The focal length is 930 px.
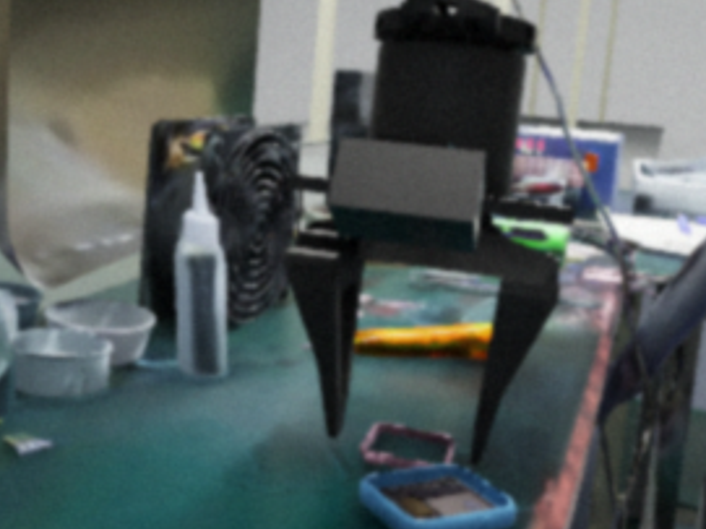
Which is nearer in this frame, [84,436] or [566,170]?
[84,436]

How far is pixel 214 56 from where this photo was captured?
0.732m

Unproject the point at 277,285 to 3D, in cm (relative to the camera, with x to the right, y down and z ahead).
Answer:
(-5.0, 1.3, 60.5)

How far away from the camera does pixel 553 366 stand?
531 mm

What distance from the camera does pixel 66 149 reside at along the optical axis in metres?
0.680

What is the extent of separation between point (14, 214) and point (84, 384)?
20.0cm

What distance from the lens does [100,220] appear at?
2.041 feet

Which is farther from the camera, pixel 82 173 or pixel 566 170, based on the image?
pixel 566 170

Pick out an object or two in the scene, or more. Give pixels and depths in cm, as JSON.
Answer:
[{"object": "squeeze bottle", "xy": [194, 261], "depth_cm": 44.1}, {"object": "fume extractor", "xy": [37, 89], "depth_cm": 67.8}]

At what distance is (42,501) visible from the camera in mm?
314

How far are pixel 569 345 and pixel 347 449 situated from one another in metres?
0.234

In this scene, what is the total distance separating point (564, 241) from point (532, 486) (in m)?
0.464

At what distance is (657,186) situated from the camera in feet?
3.991

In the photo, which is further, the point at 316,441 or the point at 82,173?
the point at 82,173

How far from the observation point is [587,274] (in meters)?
0.791

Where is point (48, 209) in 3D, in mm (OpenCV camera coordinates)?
(-201, -36, 597)

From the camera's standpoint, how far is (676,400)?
824 millimetres

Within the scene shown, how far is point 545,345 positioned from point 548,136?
0.579m
